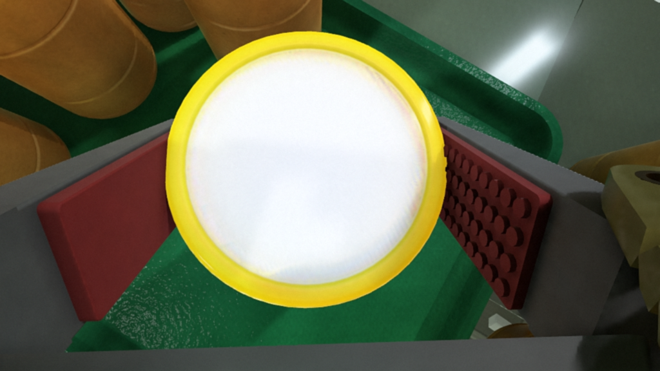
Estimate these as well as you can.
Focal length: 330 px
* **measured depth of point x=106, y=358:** 21 mm
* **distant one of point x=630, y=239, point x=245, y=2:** point x=245, y=2
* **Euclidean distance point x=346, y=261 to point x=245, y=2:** 122 mm
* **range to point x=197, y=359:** 21 mm
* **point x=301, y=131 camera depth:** 79 mm
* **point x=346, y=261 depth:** 75 mm
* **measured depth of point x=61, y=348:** 49 mm
